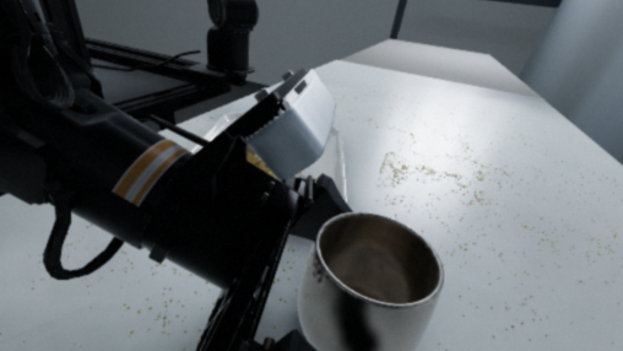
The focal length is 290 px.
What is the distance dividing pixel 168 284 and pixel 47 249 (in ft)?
0.32

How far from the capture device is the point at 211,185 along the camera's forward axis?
123 mm

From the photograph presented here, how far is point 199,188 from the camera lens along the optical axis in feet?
0.41

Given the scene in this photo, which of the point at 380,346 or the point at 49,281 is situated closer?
the point at 380,346

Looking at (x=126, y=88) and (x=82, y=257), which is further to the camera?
(x=126, y=88)

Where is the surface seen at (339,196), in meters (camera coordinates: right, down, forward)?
(0.020, 0.016, 0.215)

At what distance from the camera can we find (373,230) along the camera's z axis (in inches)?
7.31

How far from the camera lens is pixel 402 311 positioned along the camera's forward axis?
12.6 cm

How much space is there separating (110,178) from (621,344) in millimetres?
348

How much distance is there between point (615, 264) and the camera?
29.4cm

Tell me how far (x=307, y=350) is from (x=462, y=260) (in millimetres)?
211

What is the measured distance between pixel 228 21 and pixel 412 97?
1.577 ft

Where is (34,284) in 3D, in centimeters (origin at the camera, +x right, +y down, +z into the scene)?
(-19.0, 7.5, 18.8)

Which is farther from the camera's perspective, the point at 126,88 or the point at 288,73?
the point at 126,88

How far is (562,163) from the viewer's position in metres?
0.51

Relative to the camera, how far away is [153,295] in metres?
0.19

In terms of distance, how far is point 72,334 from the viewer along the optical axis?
0.17 m

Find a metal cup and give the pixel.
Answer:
(373, 262)
